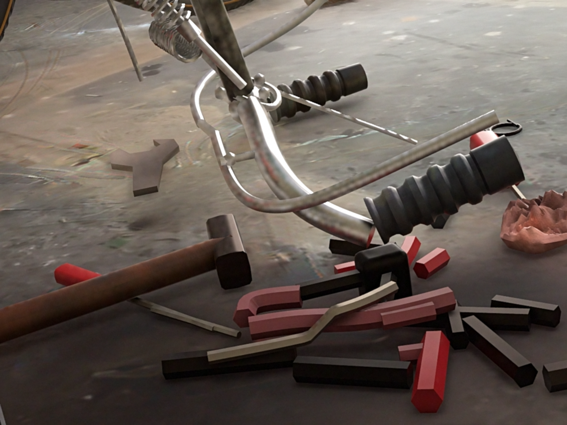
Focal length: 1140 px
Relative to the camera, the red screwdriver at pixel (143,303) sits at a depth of 80.0 cm.
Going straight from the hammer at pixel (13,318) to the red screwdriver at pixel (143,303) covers 9.0 cm.
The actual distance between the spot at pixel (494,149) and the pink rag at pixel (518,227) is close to 10.5 cm.
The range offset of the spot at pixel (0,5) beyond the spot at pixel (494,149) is 56.8 cm.
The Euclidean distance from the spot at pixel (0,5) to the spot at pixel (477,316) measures 79.2 cm.
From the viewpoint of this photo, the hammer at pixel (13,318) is 77.0 cm away.
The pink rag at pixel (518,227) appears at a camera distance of 80.6 cm.
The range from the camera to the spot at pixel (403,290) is 74.8 cm.
